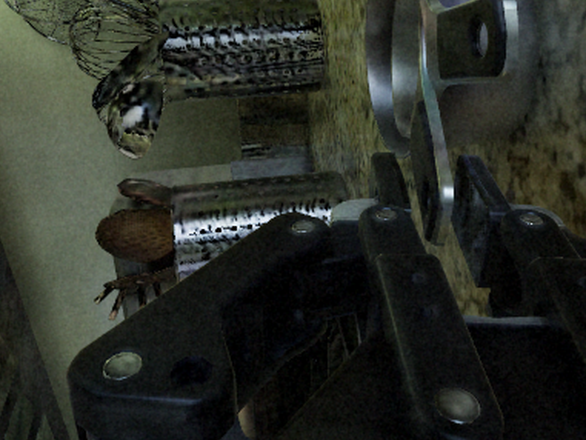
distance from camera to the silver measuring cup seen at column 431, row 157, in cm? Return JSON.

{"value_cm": 16.5}

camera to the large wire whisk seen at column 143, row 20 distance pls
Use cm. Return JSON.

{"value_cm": 64.8}

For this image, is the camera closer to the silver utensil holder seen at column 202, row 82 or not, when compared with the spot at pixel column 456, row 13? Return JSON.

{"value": false}

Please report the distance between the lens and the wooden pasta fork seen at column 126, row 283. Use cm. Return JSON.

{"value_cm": 67.7}

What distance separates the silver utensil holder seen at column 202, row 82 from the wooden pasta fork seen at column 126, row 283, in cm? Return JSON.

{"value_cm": 24.8}

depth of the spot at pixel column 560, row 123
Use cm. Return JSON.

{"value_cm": 19.3}

